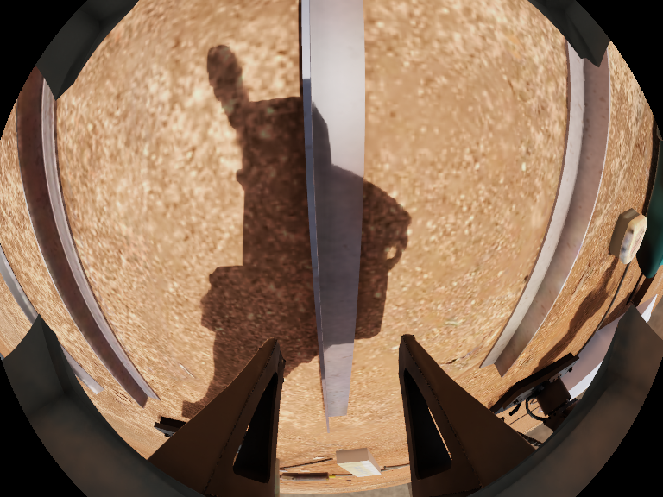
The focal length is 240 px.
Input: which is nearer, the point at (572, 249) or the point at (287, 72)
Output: The point at (287, 72)
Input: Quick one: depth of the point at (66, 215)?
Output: 9.1cm
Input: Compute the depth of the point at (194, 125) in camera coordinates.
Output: 8.4cm
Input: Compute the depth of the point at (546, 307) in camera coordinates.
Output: 14.0cm
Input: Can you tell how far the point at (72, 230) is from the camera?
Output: 9.9cm
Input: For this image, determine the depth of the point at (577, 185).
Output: 10.2cm
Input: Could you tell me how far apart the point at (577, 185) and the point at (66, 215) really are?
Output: 35.8cm
